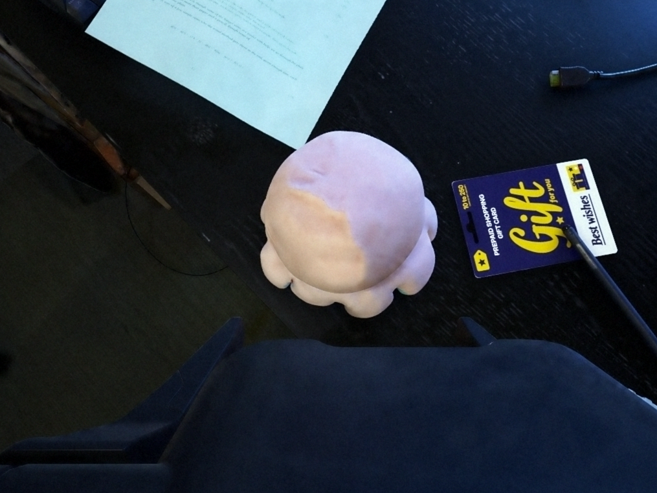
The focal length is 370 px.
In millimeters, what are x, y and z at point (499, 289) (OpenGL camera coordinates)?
(153, -39, -332)

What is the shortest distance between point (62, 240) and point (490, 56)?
118.3 centimetres

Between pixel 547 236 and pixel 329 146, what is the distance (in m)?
0.228

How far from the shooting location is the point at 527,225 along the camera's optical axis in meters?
0.341

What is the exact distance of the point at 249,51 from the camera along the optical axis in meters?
0.360

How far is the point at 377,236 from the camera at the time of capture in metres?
0.219

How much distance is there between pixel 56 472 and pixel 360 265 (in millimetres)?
201

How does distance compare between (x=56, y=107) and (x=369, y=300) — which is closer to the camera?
(x=369, y=300)

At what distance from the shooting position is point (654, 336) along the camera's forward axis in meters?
0.315

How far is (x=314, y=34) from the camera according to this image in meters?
0.376

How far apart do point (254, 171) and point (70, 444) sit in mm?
297

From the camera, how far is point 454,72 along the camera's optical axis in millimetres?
374

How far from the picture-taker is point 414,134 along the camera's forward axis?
36.1 cm

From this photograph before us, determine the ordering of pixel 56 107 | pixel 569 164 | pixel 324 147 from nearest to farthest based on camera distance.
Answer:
pixel 324 147, pixel 569 164, pixel 56 107

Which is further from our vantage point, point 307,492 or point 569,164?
point 569,164

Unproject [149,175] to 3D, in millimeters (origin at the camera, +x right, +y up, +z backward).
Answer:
(-169, 67, -352)

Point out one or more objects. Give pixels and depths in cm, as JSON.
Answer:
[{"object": "dark pen", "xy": [604, 279], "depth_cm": 32.4}, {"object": "black cable", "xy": [582, 75], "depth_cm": 36.0}, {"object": "stuffed octopus", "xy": [378, 214], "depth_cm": 21.8}, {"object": "gift card", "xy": [518, 223], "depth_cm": 34.1}]

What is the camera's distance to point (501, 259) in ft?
1.099
